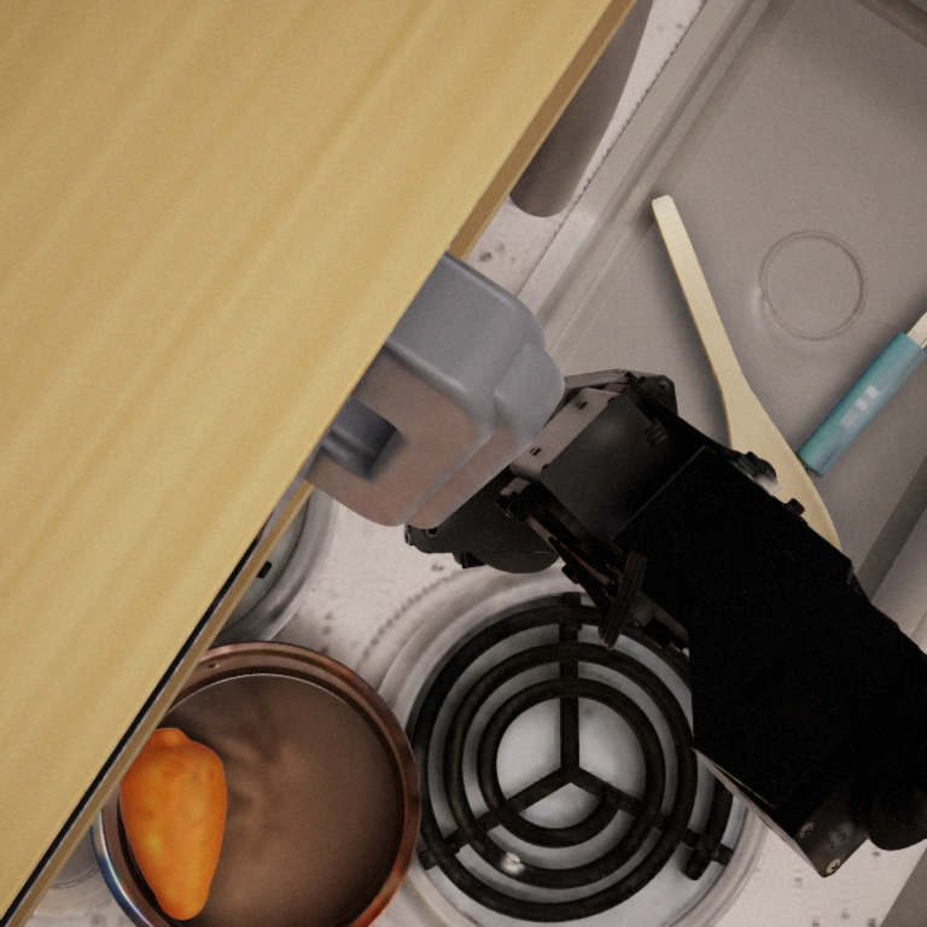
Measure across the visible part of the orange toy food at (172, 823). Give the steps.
True size ≈ 5.6 cm
Endpoints: (172, 728), (172, 917)
Apparent size = 917 - 728 = 189 px
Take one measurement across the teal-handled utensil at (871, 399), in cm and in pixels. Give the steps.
True size ≈ 1.4 cm
Endpoints: (853, 383), (882, 408)
Apparent size = sqrt((882 - 853)^2 + (408 - 383)^2) = 38 px
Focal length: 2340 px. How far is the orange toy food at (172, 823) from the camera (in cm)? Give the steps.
Depth = focal length * true size / apparent size = 2340 * 5.6 / 189 = 69.3 cm
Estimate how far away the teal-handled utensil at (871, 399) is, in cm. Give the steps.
Depth = focal length * true size / apparent size = 2340 * 1.4 / 38 = 86.2 cm
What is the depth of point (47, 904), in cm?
71.4
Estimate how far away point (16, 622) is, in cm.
28.6
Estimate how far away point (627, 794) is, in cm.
73.4
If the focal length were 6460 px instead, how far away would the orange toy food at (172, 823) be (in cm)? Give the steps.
Depth = focal length * true size / apparent size = 6460 * 5.6 / 189 = 191.4 cm
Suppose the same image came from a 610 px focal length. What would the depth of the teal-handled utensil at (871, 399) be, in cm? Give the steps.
Depth = focal length * true size / apparent size = 610 * 1.4 / 38 = 22.5 cm
